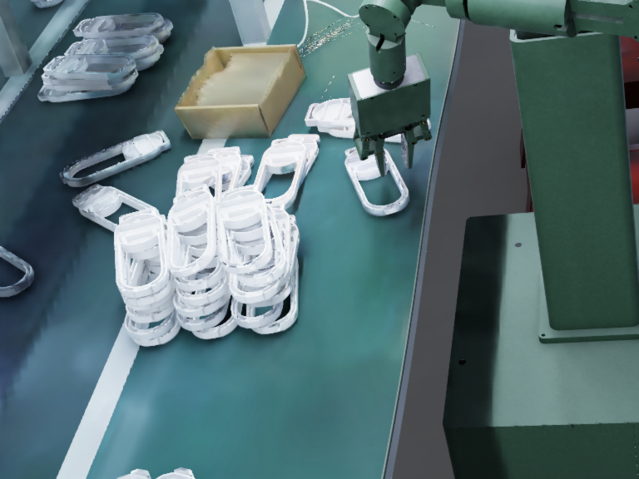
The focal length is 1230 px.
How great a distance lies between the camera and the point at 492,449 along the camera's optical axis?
1899mm

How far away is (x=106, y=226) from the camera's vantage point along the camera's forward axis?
1.751 m

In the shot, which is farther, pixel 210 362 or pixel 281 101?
pixel 281 101

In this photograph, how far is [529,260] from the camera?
216.4cm

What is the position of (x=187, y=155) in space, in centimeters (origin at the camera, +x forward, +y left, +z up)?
(187.7, 20.1, 12.9)

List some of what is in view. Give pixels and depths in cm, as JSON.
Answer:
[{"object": "cardboard box", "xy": [257, 93], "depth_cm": 187.0}]

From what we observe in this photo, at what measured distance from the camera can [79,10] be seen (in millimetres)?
2391

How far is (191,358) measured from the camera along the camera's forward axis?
1.482 m

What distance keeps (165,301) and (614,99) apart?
692 millimetres

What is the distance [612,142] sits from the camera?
1.755m

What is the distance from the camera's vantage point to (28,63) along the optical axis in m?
2.231

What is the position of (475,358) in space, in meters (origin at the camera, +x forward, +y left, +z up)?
(1.997, -0.253, -0.192)

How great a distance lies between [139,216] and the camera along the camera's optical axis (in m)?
1.579

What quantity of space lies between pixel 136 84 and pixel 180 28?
19.3 centimetres

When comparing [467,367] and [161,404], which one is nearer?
[161,404]

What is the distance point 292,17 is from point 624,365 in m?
0.827

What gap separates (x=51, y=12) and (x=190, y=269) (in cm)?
114.5

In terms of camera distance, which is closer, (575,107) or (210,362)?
(210,362)
